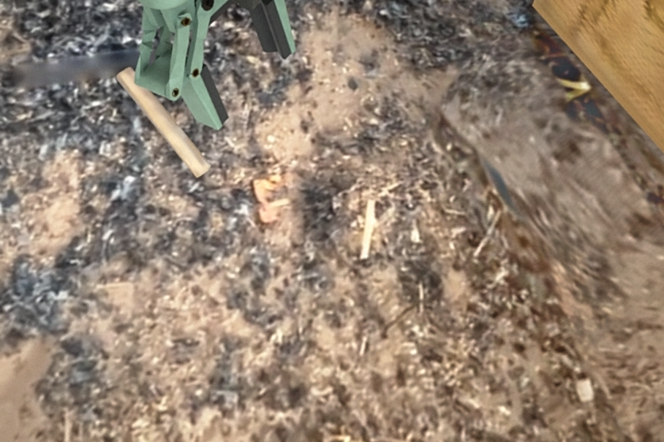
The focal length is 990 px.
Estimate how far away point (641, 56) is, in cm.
85.6
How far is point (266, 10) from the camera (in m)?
0.680
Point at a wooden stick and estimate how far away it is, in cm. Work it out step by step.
Pixel: (192, 154)
Edge pixels: (122, 70), (204, 172)
Span in pixels = sqrt((204 - 122)^2 + (172 - 70)^2) = 131 px
Physical span: about 11.9 cm
Depth = focal length * physical span / span in pixels = 990 * 11.9 / 131 = 89.9 cm
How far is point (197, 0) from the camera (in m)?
0.617
